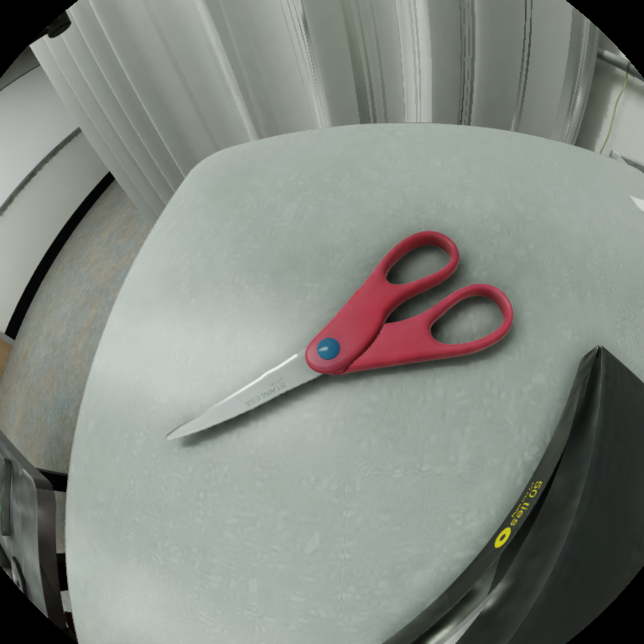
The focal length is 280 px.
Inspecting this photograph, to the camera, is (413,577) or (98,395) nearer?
(413,577)

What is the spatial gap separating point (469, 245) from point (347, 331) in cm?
8.9

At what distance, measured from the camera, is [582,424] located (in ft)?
0.210

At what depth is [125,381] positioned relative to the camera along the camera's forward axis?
0.452 feet

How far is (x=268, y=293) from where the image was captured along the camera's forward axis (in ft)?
0.480

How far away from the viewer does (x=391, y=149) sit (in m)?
0.198

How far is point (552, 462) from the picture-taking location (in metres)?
0.069

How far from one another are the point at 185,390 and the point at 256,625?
12.2 cm

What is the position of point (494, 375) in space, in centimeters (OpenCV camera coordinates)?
(7.5, 2.3, 10.3)

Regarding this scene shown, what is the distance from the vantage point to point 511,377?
3.96 inches

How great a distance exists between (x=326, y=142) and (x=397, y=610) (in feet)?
1.054

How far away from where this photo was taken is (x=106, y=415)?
0.423 feet

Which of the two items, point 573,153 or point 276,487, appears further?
point 573,153

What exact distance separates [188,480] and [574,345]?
0.652ft

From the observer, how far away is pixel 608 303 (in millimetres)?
101

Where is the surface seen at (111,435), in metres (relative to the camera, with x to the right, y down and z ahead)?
(-0.125, 0.067, 0.122)

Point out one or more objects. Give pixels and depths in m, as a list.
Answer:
- red scissors (396,345): 0.109 m

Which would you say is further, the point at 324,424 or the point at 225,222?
the point at 225,222
